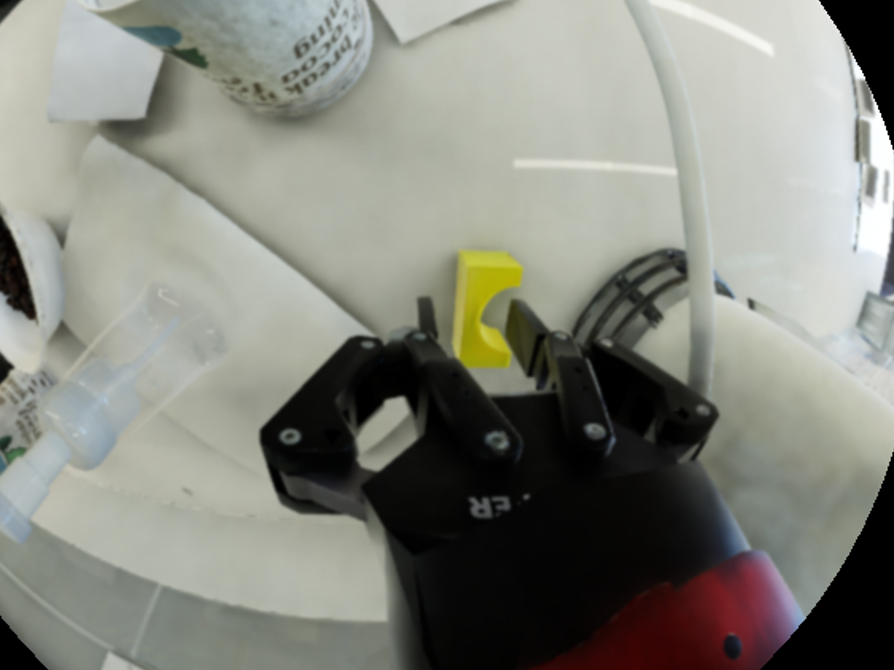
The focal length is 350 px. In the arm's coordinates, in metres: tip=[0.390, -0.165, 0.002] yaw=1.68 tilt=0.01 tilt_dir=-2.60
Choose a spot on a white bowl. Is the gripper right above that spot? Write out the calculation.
White bowl: pixel (34, 242)
Spot straight below the gripper: (464, 308)
Gap right in the image ~ -0.312 m
Gap up in the image ~ 0.047 m
Image right, in the arm's axes = (cos(yaw), sin(yaw)) = (cos(1.68), sin(1.68)) = (-0.109, 0.994)
Image up, in the arm's axes = (-sin(yaw), cos(yaw)) = (-0.994, -0.109)
Move = gap right * image right + gap up * image up = -0.312 * (-0.109, 0.994) + 0.047 * (-0.994, -0.109) = (-0.013, -0.315) m
Goal = tip + move = (0.390, -0.165) + (-0.013, -0.315) = (0.377, -0.480) m
Length of the move = sqrt((-0.013)**2 + (-0.315)**2) = 0.315 m
Lined up (within 0.02 m)? 0.315 >= 0.02, so no
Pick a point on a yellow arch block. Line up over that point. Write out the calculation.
Yellow arch block: pixel (474, 293)
Spot straight below the gripper: (464, 308)
Gap right in the image ~ 0.005 m
Gap up in the image ~ 0.009 m
Image right, in the arm's axes = (cos(yaw), sin(yaw)) = (cos(1.68), sin(1.68)) = (-0.109, 0.994)
Image up, in the arm's axes = (-sin(yaw), cos(yaw)) = (-0.994, -0.109)
Move = gap right * image right + gap up * image up = 0.005 * (-0.109, 0.994) + 0.009 * (-0.994, -0.109) = (-0.009, 0.004) m
Goal = tip + move = (0.390, -0.165) + (-0.009, 0.004) = (0.381, -0.161) m
Length of the move = sqrt((-0.009)**2 + 0.004**2) = 0.010 m
Lined up already (within 0.02 m)? 0.010 < 0.02, so yes
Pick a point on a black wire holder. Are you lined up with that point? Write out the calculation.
Black wire holder: pixel (640, 303)
Spot straight below the gripper: (464, 308)
Gap right in the image ~ 0.110 m
Gap up in the image ~ 0.007 m
Image right, in the arm's axes = (cos(yaw), sin(yaw)) = (cos(1.68), sin(1.68)) = (-0.109, 0.994)
Image up, in the arm's axes = (-sin(yaw), cos(yaw)) = (-0.994, -0.109)
Move = gap right * image right + gap up * image up = 0.110 * (-0.109, 0.994) + 0.007 * (-0.994, -0.109) = (-0.019, 0.109) m
Goal = tip + move = (0.390, -0.165) + (-0.019, 0.109) = (0.371, -0.056) m
Length of the move = sqrt((-0.019)**2 + 0.109**2) = 0.111 m
Lined up (within 0.02 m)? 0.111 >= 0.02, so no
